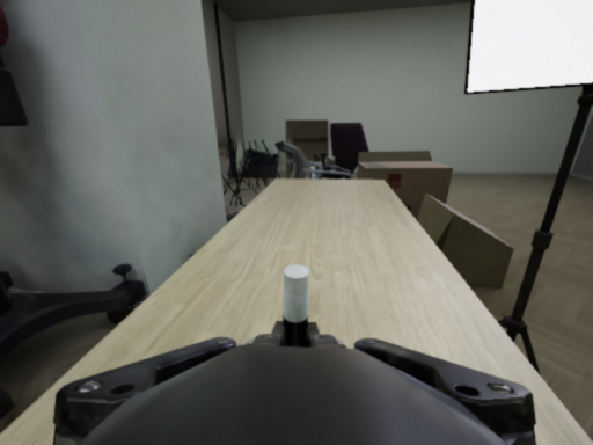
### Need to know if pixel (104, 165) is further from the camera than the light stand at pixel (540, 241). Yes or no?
yes

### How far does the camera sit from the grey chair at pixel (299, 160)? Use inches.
72.6

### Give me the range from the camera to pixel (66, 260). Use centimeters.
140.9

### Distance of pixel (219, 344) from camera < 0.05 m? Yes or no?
no

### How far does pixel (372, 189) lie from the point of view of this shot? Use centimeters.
105.0

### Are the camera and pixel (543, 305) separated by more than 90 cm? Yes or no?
yes

